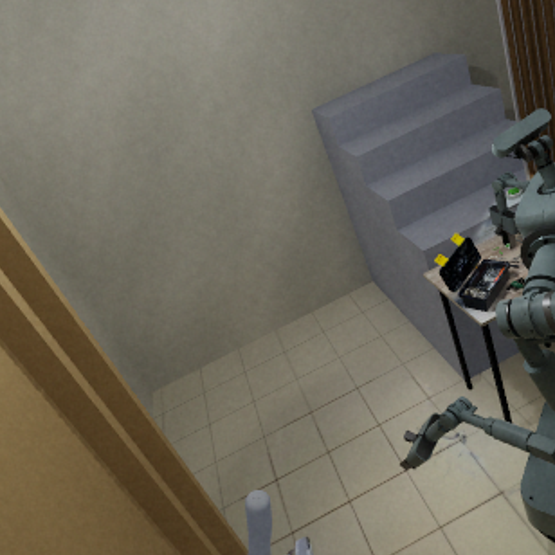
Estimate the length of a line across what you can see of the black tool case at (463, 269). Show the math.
Real size ~ 27.3 cm
Endpoints: (440, 254), (498, 293)
Apparent size = sqrt((498 - 440)**2 + (293 - 254)**2) = 70 px
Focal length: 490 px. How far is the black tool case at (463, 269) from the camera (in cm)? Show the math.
Depth = focal length * real size / apparent size = 490 * 27.3 / 70 = 191.1 cm
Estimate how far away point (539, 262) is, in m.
1.10
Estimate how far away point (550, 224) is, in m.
1.16
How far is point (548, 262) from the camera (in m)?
1.09
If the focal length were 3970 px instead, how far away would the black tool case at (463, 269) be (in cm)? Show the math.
Depth = focal length * real size / apparent size = 3970 * 27.3 / 70 = 1548.3 cm
